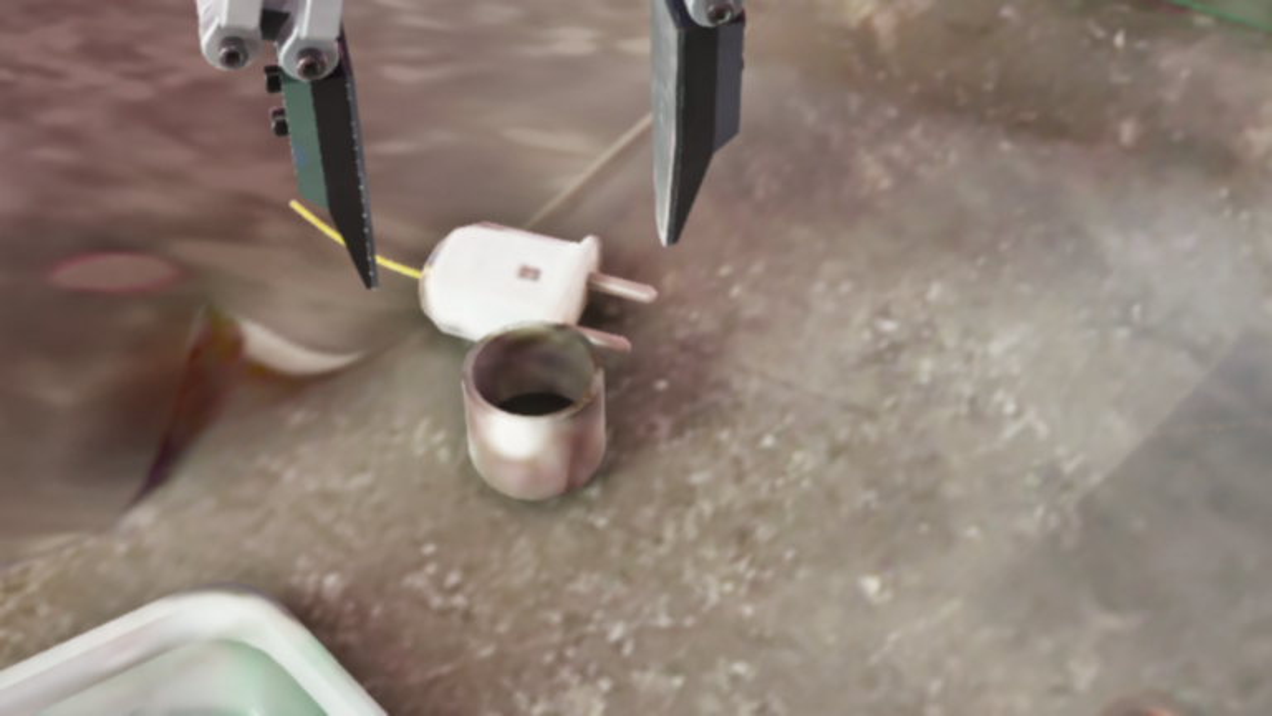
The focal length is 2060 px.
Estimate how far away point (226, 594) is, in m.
0.409
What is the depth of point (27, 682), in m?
0.397
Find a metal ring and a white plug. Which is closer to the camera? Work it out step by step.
Metal ring: at (549, 438), depth ≈ 42.9 cm
White plug: at (524, 270), depth ≈ 47.3 cm
Compare the depths: 42.9 < 47.3
Closer to the camera: metal ring
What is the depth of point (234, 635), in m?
0.413
